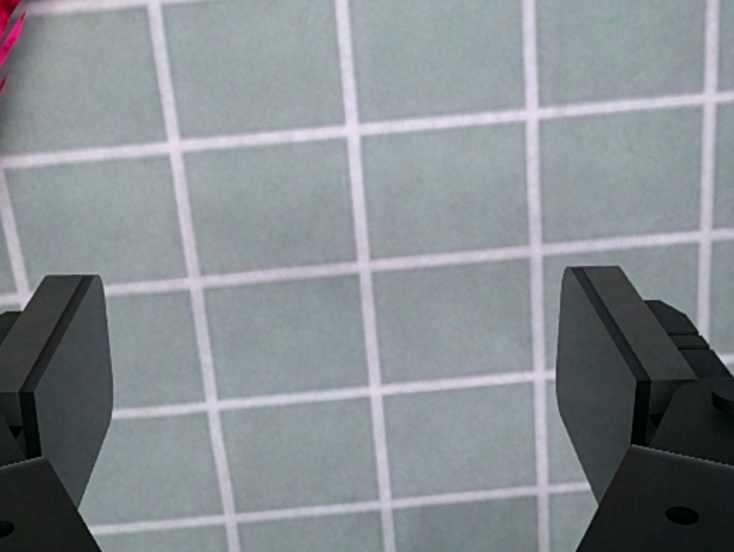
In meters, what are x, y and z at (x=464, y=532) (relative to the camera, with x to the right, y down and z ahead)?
(0.030, 0.078, 0.346)

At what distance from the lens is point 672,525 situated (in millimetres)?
85

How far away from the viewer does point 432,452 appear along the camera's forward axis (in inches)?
13.19

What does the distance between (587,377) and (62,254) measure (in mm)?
199

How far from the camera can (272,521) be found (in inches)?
13.43

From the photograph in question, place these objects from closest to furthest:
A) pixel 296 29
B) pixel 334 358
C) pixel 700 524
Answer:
pixel 700 524 < pixel 296 29 < pixel 334 358

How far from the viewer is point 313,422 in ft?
1.081

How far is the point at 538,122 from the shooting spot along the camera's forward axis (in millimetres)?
300

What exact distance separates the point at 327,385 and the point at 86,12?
0.396ft

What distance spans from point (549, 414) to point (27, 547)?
26.2 cm

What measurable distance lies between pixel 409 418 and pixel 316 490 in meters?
0.036

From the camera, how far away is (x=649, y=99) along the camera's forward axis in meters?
0.300

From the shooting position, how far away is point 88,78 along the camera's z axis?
291mm

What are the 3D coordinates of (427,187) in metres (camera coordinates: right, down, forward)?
(0.016, -0.024, 0.306)

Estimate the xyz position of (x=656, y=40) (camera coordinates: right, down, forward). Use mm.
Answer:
(74, -60, 294)

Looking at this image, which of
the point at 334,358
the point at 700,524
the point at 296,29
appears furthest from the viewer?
the point at 334,358

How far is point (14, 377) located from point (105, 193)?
0.611ft

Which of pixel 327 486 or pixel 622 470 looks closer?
pixel 622 470

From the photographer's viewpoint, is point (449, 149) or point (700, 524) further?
point (449, 149)

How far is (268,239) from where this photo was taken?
30.9 centimetres

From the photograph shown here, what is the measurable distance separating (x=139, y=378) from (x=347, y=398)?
5.9 centimetres

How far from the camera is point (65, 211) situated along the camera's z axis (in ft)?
0.994
